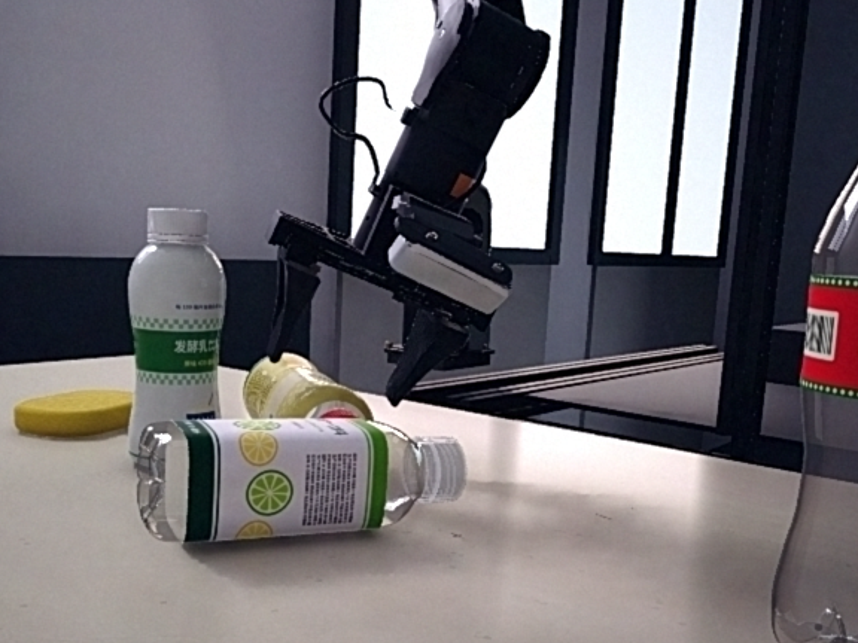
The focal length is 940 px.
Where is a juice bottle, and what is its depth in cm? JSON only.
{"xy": [209, 472], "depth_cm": 46.8}
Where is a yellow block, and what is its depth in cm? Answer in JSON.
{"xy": [113, 410], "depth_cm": 73.8}
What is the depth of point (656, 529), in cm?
55.4
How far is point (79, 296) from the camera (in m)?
1.674
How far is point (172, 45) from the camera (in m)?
1.776
